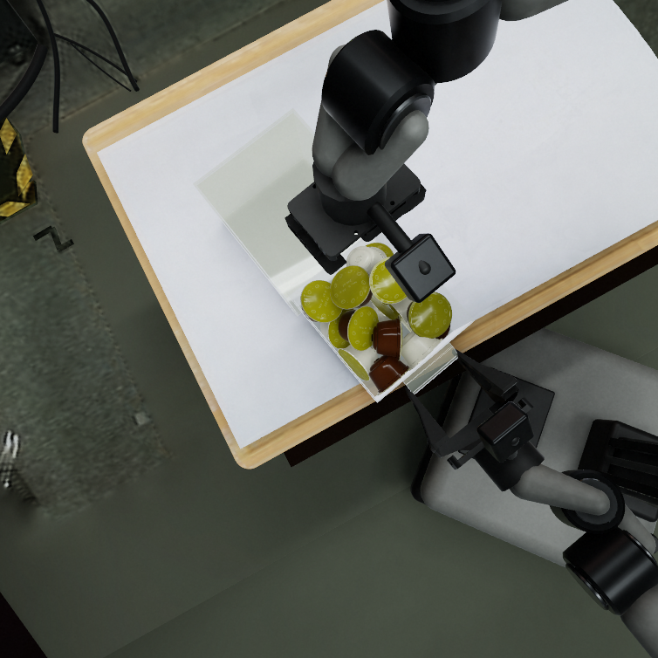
distance the brown pod located at <393, 330> to the spot at pixel <177, 192>	0.388 meters
larger camera distance the white pod located at <414, 344> or the spot at pixel <446, 414>	The spot at pixel <446, 414>
farther target (the spot at pixel <366, 512>, the brown pod located at <393, 330>)	The spot at pixel <366, 512>
the spot at pixel <177, 192> camera distance	0.659 meters
d(the white pod located at <414, 344>, the spot at pixel <446, 414>)	0.591 meters
closer to viewer the spot at pixel <202, 603> vs the green-lidded pod located at <434, 314>	The green-lidded pod located at <434, 314>
